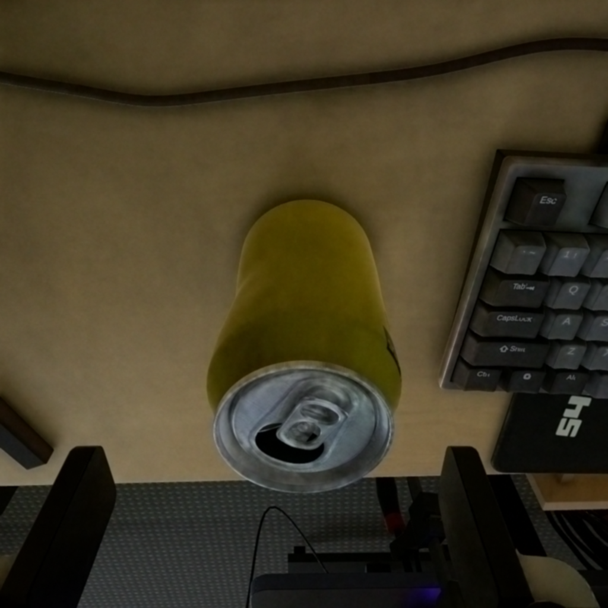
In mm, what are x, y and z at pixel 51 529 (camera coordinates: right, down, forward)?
(-52, 46, 98)

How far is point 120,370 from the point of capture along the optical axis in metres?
0.291

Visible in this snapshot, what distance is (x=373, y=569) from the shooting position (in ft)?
5.169

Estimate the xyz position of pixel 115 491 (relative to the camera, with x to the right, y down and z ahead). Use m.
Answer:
(-0.050, 0.050, 0.128)

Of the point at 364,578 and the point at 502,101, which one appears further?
the point at 364,578

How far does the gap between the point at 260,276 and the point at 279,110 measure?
8.5 cm

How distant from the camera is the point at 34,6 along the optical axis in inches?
7.53

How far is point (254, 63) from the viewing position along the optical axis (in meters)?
0.203

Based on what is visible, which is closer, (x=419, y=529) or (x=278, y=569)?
(x=419, y=529)

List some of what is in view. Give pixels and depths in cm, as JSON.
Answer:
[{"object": "yellow soda can", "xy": [308, 285], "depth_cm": 15.5}, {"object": "dark cable", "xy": [306, 86], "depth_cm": 20.1}]

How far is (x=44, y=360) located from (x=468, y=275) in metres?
0.246

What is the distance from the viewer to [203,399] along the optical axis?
0.998ft

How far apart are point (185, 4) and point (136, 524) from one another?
1.763 m

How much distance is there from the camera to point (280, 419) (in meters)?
0.146

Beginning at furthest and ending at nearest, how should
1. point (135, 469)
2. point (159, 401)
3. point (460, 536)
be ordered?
point (135, 469)
point (159, 401)
point (460, 536)

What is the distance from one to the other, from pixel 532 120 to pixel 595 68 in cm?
3.0

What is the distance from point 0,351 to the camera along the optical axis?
0.928 ft

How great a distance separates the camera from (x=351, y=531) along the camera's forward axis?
1.661 metres
